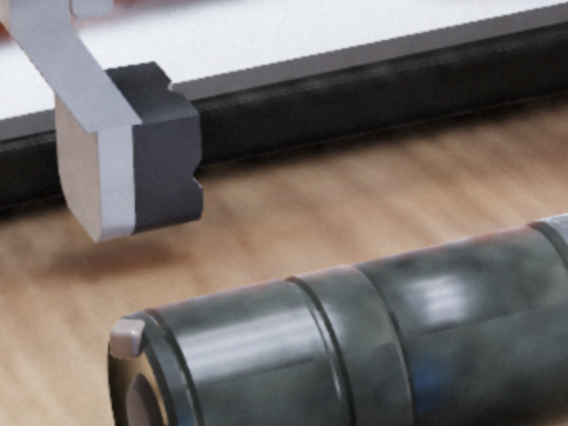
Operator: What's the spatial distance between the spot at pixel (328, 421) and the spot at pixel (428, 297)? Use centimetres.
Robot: ~1.9cm
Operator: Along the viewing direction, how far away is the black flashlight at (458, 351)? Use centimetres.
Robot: ~40.7cm
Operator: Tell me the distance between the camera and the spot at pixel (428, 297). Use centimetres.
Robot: ~40.9cm
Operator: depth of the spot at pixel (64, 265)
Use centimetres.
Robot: ~48.9cm
